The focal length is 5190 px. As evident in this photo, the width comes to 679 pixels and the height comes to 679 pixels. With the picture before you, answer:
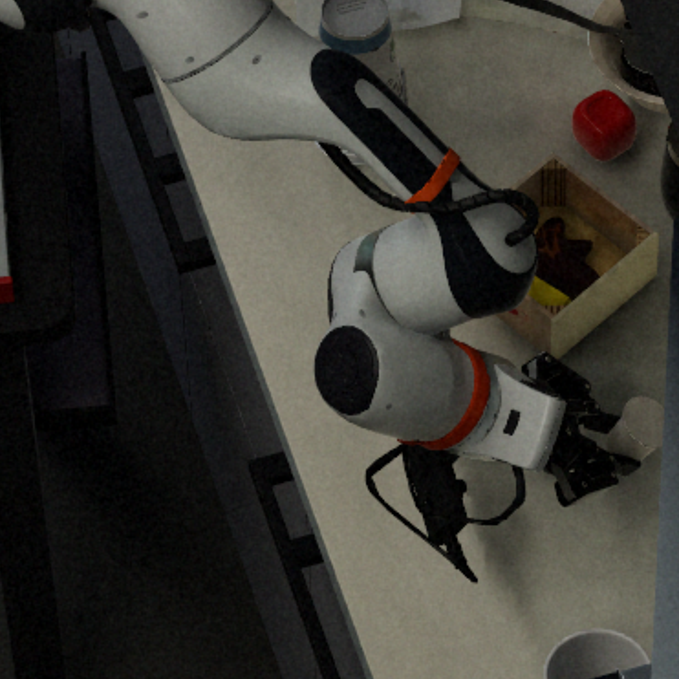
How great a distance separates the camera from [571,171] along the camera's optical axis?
4.58 meters

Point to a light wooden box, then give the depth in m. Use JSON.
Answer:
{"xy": [634, 266], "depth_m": 4.538}

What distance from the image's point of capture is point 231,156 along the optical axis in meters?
4.67

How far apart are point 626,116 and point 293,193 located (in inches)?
12.03

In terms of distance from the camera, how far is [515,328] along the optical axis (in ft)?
14.94

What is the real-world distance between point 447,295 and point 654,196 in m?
0.51

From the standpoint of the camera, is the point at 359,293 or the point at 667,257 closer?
the point at 359,293

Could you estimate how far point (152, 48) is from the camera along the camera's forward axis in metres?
4.14

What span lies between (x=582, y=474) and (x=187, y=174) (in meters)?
0.56

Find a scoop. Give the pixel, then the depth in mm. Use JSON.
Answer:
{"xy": [540, 6], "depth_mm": 4670}

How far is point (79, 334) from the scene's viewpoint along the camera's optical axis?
16.180 feet

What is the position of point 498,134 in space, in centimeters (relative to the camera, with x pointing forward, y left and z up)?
(468.0, -14.3, 18.5)

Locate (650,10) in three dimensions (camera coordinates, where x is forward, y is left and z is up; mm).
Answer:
(3903, -234, 248)

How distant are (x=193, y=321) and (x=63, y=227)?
486 mm

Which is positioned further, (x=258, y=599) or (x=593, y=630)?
(x=258, y=599)

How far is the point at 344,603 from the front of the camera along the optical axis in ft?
14.47

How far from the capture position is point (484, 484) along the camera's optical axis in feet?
14.66

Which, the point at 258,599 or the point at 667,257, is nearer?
the point at 667,257

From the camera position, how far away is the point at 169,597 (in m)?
5.36
